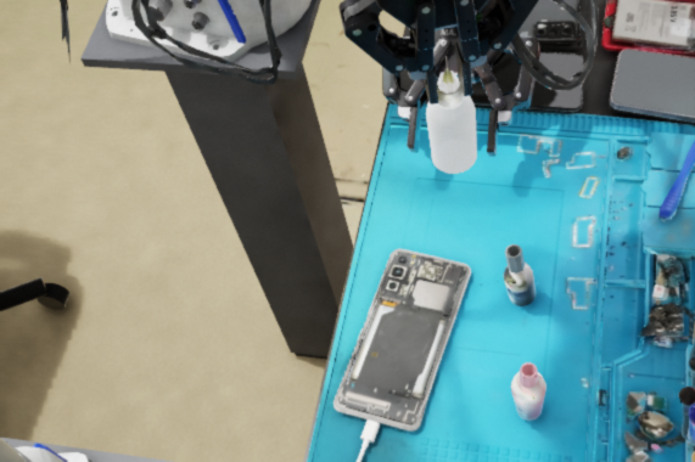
[request] i wonder if the translucent dropper bottle at 443,135 is wider than 0.02 metres
Reply YES or NO.
[reply] YES.
